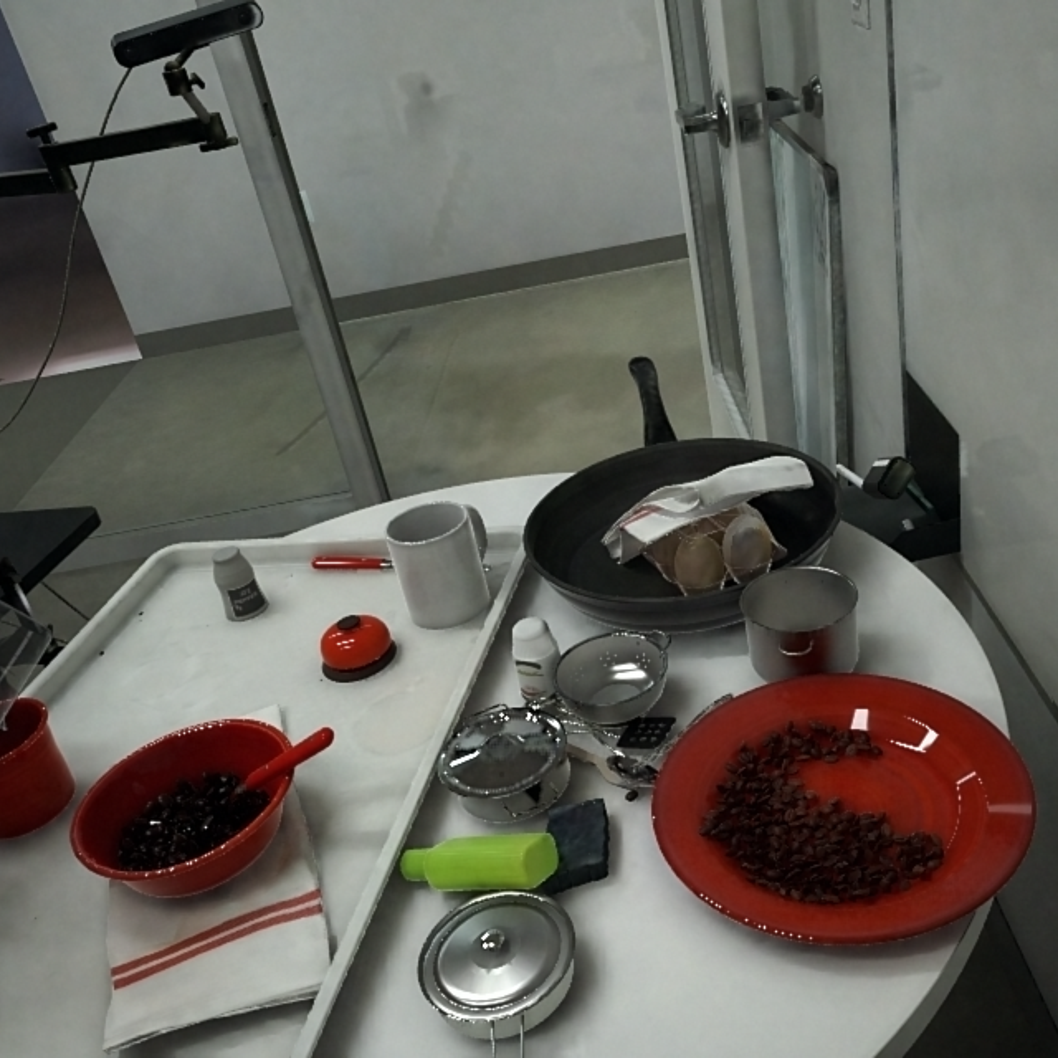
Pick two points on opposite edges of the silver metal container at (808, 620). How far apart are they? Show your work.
True span ≈ 8.8 cm
Opposite edges: (745, 629), (856, 614)
Span in the image = √((856 - 745)² + (629 - 614)²) = 112 px
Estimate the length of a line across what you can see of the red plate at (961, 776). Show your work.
True span ≈ 25.7 cm
Opposite edges: (651, 809), (1036, 809)
Span in the image = 1036 - 651 = 385 px
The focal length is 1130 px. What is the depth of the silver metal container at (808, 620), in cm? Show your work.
Distance from the camera = focal length × true span / span in the image = 1130 × 8.8 / 112 = 88.8 cm
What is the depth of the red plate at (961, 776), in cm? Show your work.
Distance from the camera = focal length × true span / span in the image = 1130 × 25.7 / 385 = 75.4 cm
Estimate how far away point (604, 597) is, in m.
0.980
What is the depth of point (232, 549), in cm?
114.0
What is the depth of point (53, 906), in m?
0.840
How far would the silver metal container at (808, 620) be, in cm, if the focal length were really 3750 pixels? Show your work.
Distance from the camera = focal length × true span / span in the image = 3750 × 8.8 / 112 = 294.6 cm
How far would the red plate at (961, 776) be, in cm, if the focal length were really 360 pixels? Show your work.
Distance from the camera = focal length × true span / span in the image = 360 × 25.7 / 385 = 24.0 cm
